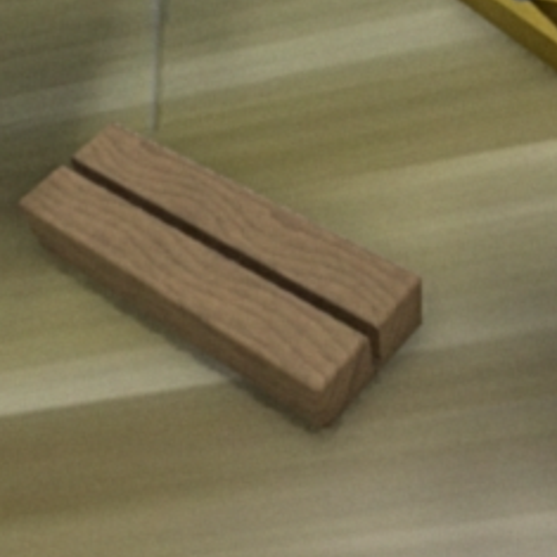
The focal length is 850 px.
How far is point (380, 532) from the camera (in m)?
0.234
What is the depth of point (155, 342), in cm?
28.6
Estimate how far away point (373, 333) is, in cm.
24.7
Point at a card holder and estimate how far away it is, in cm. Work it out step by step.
Pixel: (119, 233)
Opposite edges: (175, 331), (263, 196)
Size in pixels = √((263 − 175)² + (331 − 196)²) = 161 px
Physical size ≈ 5.3 cm
Distance from the camera = focal length × physical size / size in pixels = 850 × 5.3 / 161 = 28.0 cm
